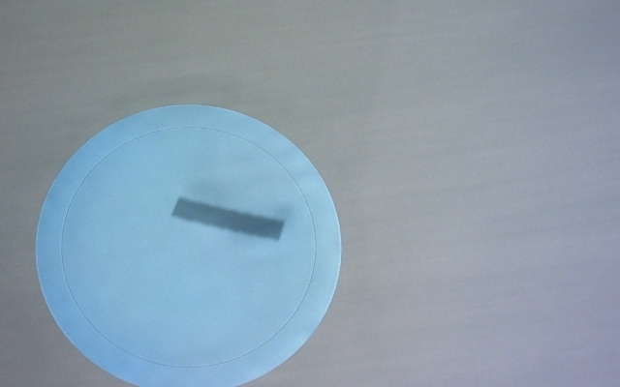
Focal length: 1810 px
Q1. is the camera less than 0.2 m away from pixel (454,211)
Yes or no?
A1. no

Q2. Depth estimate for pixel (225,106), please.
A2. 0.447 m

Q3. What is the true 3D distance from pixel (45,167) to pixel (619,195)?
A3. 0.141 m

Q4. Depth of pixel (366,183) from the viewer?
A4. 0.442 m

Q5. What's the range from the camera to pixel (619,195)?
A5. 0.445 m

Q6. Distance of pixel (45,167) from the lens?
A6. 0.439 m

